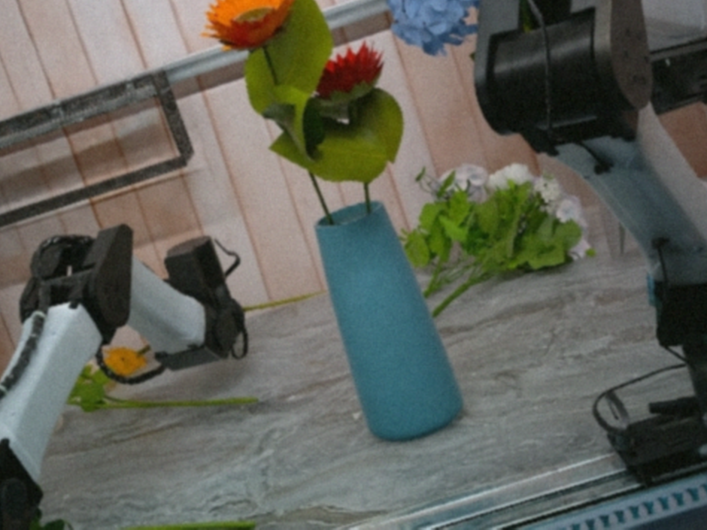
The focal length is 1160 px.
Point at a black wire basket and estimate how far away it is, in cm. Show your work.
Pixel: (184, 147)
Opposite edges: (41, 107), (73, 202)
Size in the image = sqrt((73 - 41)**2 + (202 - 107)**2) = 100 px
True size ~ 13.9 cm
Distance from the camera = focal length * true size / size in the image = 1160 * 13.9 / 100 = 161.2 cm
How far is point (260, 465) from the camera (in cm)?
114.6
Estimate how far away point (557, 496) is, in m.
0.891
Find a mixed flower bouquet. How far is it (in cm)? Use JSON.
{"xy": [564, 218], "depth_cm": 142.7}
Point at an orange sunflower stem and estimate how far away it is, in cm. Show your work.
Pixel: (276, 58)
Opposite edges: (247, 92), (330, 32)
Size in the image = sqrt((330 - 247)**2 + (92 - 32)**2) = 102 px
True size ~ 9.1 cm
Distance from the camera = focal length * true size / size in the image = 1160 * 9.1 / 102 = 103.5 cm
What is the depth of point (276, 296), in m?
1.703
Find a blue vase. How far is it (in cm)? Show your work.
Pixel: (358, 256)
Opposite edges: (346, 206), (423, 437)
Size in the image = sqrt((423 - 346)**2 + (437 - 206)**2) = 243 px
True size ~ 22.8 cm
Distance from the camera = focal length * true size / size in the image = 1160 * 22.8 / 243 = 108.8 cm
